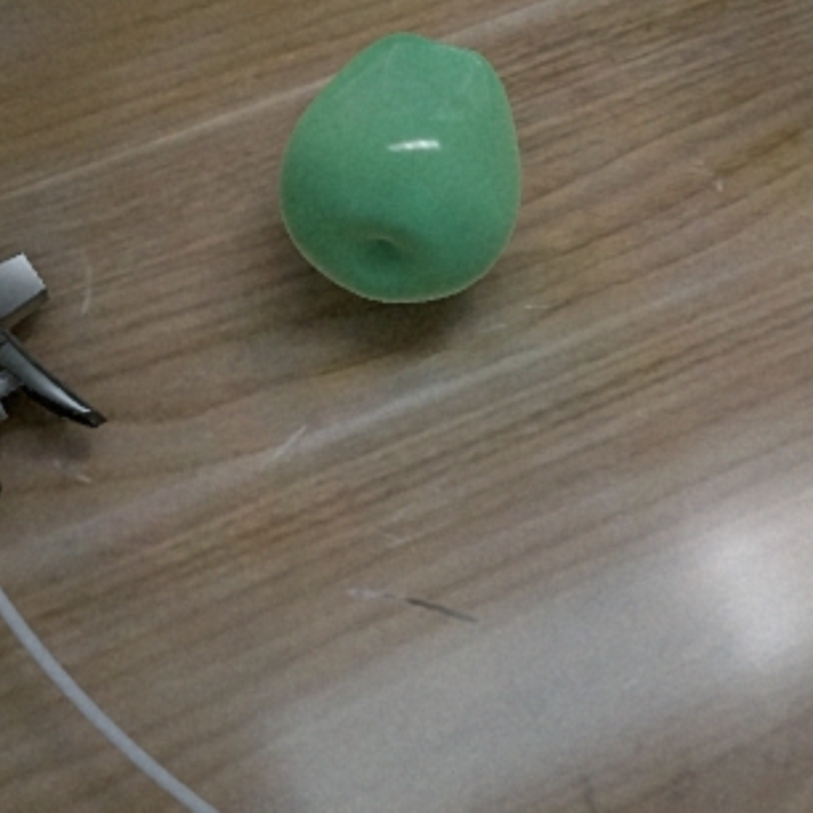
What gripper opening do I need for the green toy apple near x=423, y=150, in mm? ~67 mm.
